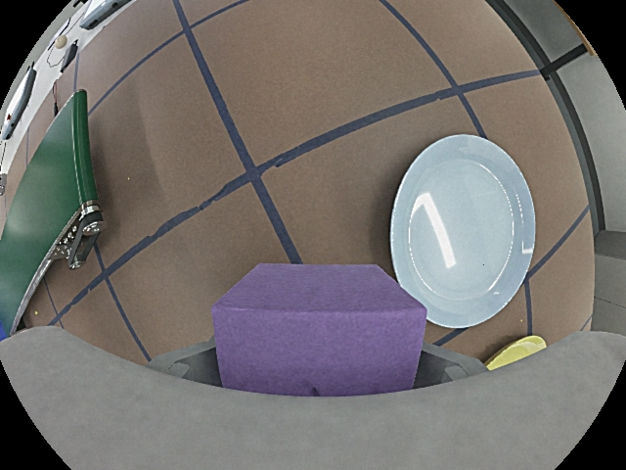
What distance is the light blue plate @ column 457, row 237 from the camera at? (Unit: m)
Close to 0.193 meters.
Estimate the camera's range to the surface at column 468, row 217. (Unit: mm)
It's 191 millimeters away.
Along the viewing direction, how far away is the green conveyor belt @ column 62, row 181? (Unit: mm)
The camera is 133 millimeters from the green conveyor belt @ column 62, row 181.
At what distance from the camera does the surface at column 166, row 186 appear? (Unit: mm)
Close to 201 millimeters.
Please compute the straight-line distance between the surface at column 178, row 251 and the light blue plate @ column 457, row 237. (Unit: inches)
roughly 10.8 inches
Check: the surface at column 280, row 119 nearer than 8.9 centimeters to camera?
no
